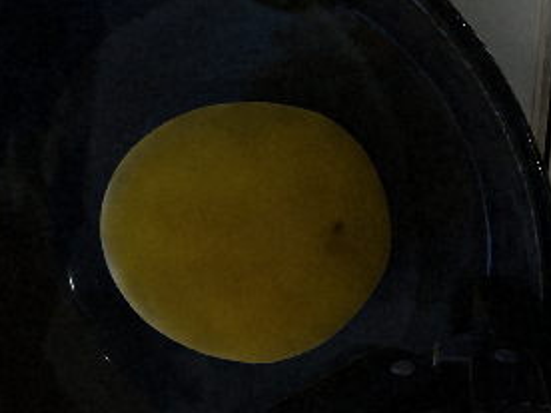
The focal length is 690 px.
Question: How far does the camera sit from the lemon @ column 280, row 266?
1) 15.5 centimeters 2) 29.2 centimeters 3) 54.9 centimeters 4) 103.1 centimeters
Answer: 1

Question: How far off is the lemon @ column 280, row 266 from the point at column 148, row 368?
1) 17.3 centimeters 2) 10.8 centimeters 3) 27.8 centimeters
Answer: 2

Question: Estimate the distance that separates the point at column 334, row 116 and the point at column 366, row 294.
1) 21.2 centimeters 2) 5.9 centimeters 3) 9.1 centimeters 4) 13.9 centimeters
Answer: 2

